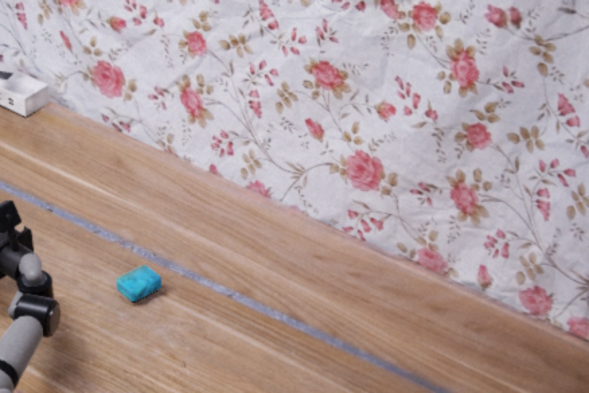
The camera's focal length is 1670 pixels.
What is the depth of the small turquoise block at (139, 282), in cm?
300.6
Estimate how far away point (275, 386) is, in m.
2.751
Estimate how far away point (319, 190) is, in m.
3.058
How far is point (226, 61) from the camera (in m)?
3.062
